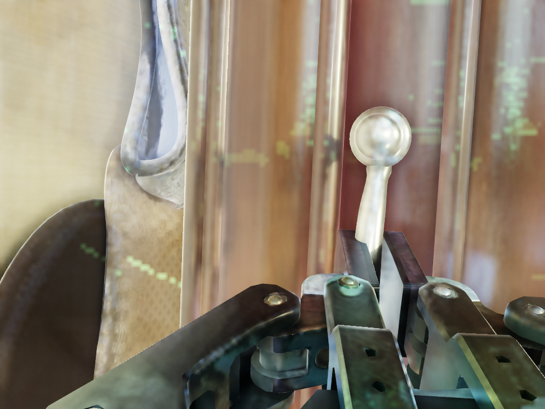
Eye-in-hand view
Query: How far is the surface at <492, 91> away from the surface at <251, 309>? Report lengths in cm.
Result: Roughly 10.2 cm
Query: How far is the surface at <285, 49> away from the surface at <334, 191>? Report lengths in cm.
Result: Roughly 5.2 cm
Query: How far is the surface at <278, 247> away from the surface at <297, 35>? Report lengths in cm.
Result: Roughly 7.4 cm
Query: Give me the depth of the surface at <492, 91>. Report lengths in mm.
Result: Roughly 157 mm
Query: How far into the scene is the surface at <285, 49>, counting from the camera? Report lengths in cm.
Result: Roughly 18.0 cm
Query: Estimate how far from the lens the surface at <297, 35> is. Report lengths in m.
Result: Roughly 0.179 m
